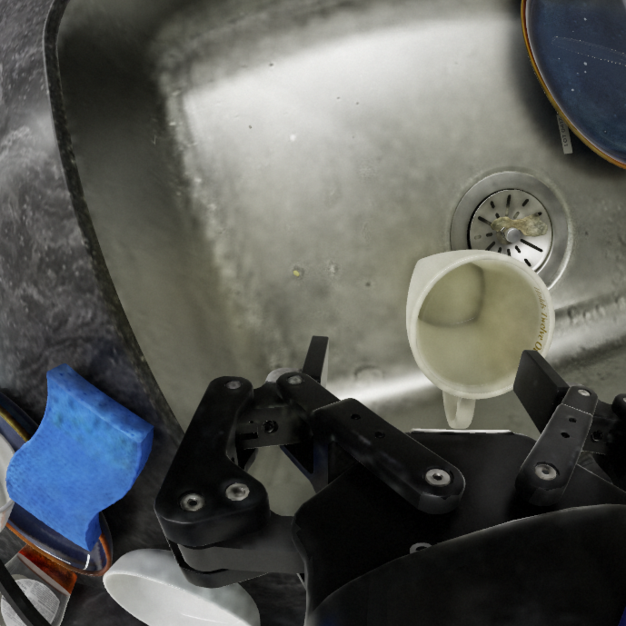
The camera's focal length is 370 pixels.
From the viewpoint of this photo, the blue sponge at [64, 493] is 183 mm away.
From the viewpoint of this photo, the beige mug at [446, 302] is 207 mm away.
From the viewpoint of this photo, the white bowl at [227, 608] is 201 mm away.
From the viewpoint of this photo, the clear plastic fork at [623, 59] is 182 mm away.
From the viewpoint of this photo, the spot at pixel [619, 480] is 86 mm away.
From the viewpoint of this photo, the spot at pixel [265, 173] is 293 mm away.
